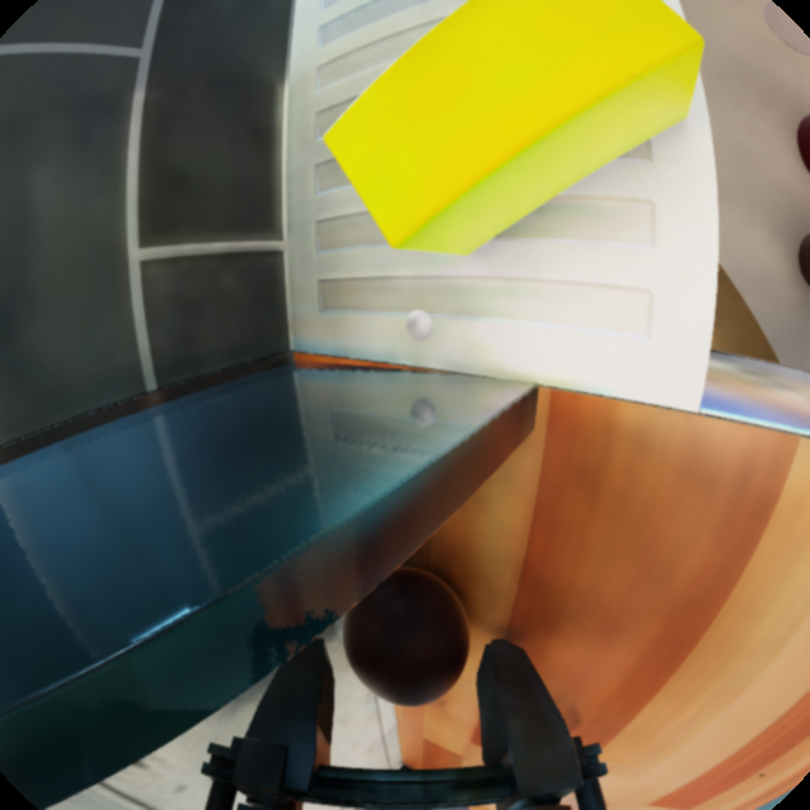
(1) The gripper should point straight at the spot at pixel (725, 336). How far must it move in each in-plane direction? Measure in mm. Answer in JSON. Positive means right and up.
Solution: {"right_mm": 133, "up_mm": 96}
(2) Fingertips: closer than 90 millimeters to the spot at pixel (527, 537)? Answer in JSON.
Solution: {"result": true}
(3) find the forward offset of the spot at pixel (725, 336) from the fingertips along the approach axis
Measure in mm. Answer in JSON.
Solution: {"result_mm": 52}
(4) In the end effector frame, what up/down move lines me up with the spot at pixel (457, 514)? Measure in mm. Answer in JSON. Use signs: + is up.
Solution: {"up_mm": 44}
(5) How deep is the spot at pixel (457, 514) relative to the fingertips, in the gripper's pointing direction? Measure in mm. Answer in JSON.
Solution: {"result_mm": 21}
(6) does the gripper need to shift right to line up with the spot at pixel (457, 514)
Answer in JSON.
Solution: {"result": true}
